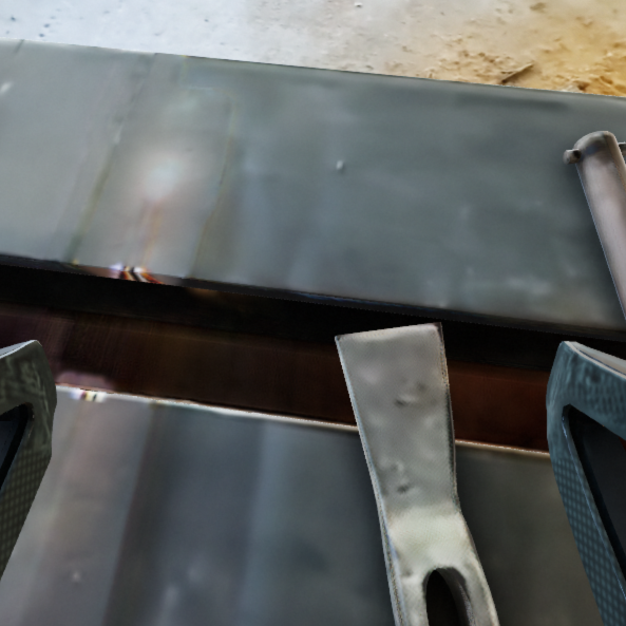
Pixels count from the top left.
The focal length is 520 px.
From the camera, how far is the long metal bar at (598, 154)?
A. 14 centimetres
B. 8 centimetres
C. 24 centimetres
C

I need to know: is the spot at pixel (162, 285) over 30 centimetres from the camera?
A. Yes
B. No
A

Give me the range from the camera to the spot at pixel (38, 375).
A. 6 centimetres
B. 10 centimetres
B

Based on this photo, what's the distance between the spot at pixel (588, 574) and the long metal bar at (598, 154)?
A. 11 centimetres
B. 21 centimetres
B

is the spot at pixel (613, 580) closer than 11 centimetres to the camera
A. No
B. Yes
B

